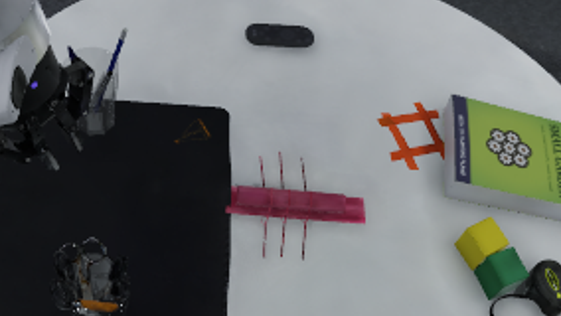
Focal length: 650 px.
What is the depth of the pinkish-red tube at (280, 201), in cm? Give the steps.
Actual span ~ 17.6 cm
Opposite edges: (231, 186), (349, 223)
Span in pixels = sqrt((349 - 231)**2 + (223 - 186)**2) = 124 px
Distance = focal length * actual span / span in pixels = 650 * 17.6 / 124 = 92.3 cm
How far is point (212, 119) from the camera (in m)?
0.981
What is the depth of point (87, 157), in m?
0.916
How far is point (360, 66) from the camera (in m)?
1.089
